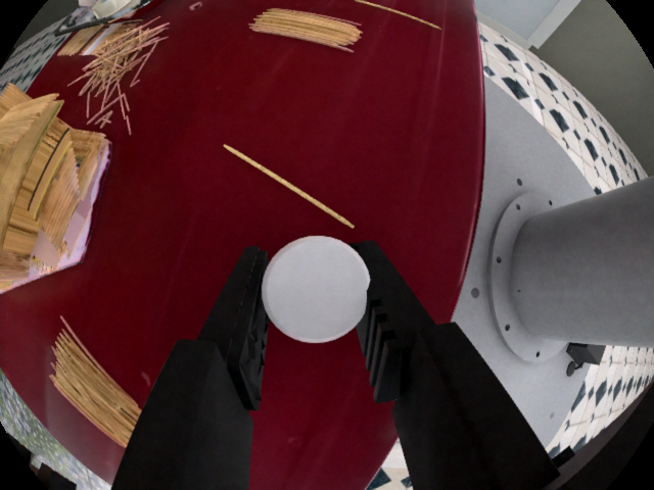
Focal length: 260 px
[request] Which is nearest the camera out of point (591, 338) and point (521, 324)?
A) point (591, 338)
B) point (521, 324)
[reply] A
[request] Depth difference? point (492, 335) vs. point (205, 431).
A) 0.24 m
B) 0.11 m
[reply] A
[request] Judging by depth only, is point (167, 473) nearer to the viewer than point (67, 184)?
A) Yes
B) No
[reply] A
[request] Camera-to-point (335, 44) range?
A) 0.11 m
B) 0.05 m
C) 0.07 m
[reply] A
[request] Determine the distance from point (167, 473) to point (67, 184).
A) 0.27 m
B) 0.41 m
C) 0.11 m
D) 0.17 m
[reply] C
